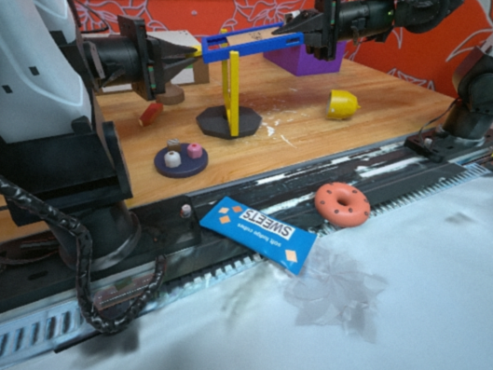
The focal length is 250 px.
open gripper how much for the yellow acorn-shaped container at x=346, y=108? About 7.0 cm.
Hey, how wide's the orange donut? I'd estimate 6.6 cm.
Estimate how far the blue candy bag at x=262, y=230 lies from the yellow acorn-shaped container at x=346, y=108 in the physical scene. I get 34.9 cm.
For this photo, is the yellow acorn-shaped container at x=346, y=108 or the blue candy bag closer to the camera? The blue candy bag, it seems.
